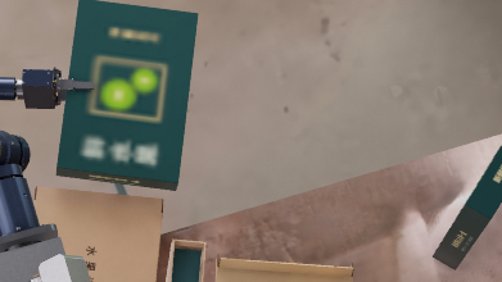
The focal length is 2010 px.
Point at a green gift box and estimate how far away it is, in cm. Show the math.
Position in the image: (155, 59)
Edges: (116, 183), (139, 5)
Size in the image = √((139 − 116)² + (183 − 5)²) = 179 px
True size ≈ 45.3 cm
Distance from the camera = focal length × true size ÷ size in the image = 2010 × 45.3 ÷ 179 = 508.7 cm
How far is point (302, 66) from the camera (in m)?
5.769
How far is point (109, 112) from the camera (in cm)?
484.5
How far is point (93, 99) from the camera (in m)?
4.852
